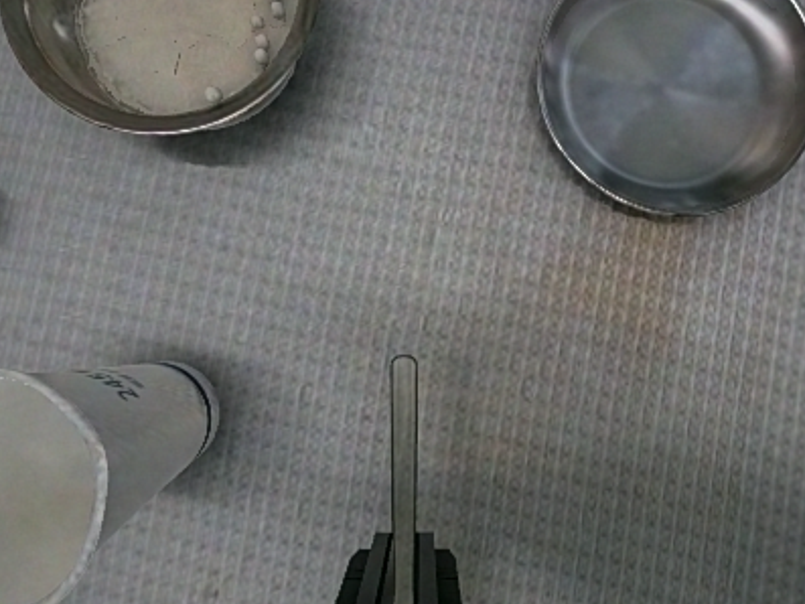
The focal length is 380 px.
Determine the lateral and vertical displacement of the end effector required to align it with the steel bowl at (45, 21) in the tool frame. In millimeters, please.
Go 160 millimeters to the left and 216 millimeters up.
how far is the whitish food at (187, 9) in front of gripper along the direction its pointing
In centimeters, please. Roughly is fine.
Close to 4 centimeters.
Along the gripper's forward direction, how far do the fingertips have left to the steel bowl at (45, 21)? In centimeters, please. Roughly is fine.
3 centimeters.
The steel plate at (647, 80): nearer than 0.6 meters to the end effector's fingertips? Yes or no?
yes
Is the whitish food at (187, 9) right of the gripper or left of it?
Left, judging by the image.
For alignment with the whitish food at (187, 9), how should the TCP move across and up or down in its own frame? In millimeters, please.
To center the whitish food at (187, 9) on the tool axis, the gripper moves 104 millimeters to the left and 230 millimeters up.
